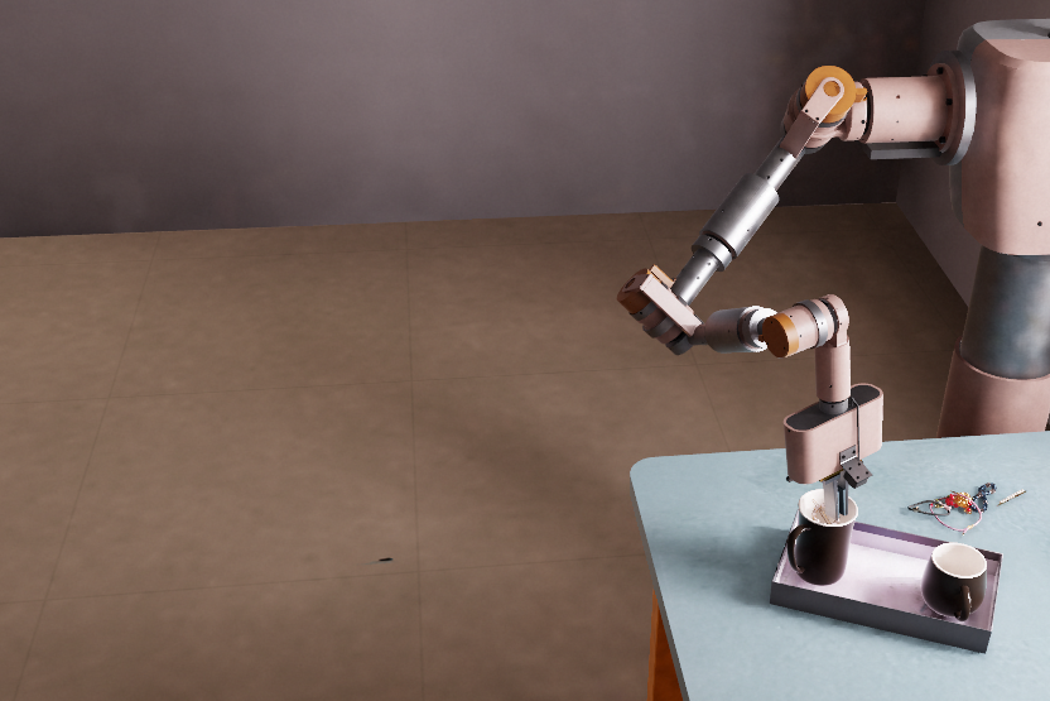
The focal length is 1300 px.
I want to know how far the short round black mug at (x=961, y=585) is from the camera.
1.71 m
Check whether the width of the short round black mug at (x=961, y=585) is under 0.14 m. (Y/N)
Y
